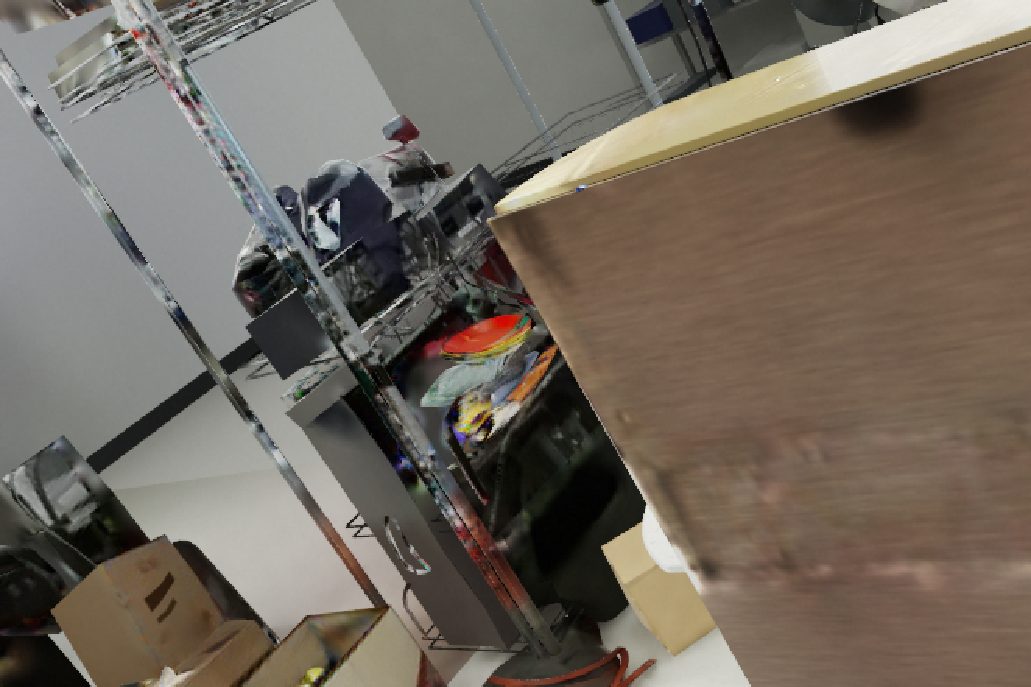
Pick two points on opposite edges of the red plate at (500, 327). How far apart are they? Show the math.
True span ≈ 16.4 cm
Opposite edges: (442, 349), (530, 320)
Span in the image = sqrt((530 - 442)^2 + (349 - 320)^2) = 93 px
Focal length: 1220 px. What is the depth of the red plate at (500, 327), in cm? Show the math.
Depth = focal length * true span / span in the image = 1220 * 16.4 / 93 = 215.1 cm
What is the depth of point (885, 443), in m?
1.028
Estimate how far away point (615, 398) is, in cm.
116.8
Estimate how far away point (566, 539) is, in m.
2.312
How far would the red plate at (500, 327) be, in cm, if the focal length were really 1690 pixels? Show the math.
Depth = focal length * true span / span in the image = 1690 * 16.4 / 93 = 298.0 cm
